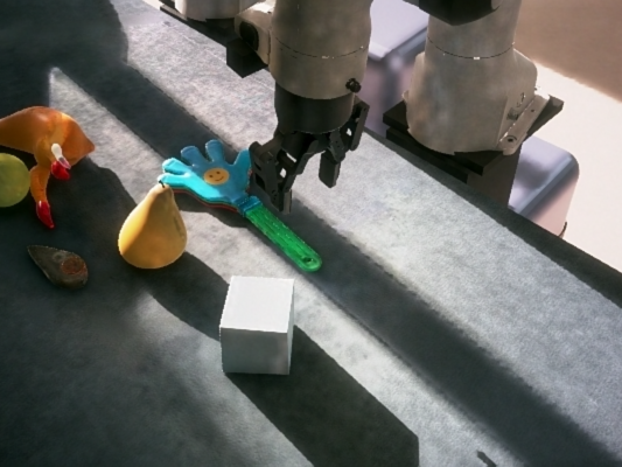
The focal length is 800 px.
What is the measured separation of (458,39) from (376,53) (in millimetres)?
286

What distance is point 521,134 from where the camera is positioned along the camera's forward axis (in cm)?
108.6

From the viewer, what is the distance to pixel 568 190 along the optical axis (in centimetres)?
161.3

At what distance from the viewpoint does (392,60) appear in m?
1.23

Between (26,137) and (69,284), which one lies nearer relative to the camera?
(69,284)

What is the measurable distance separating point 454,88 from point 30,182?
1.791 feet

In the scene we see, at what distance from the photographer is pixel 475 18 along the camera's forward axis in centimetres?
68.2

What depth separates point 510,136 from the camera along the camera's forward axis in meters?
1.08

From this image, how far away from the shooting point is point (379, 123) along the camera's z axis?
1312 millimetres

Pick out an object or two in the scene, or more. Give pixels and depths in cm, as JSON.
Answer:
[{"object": "green handled toy", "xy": [193, 178], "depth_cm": 101.8}, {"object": "yellow pear", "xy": [154, 234], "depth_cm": 89.6}, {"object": "orange rubber chicken", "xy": [64, 134], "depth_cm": 101.5}, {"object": "white cube", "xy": [266, 334], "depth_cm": 78.4}]

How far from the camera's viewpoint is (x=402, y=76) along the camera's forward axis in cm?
125.4

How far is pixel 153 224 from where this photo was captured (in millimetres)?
895

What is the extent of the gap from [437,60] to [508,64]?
0.09 meters

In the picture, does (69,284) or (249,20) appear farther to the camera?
(69,284)

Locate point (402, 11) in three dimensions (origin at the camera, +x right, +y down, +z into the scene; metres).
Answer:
(0.149, -0.365, 1.315)

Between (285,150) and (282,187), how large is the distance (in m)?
0.05

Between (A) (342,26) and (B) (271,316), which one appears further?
(B) (271,316)

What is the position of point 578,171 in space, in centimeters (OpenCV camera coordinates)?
(54.2, -12.7, 162.0)
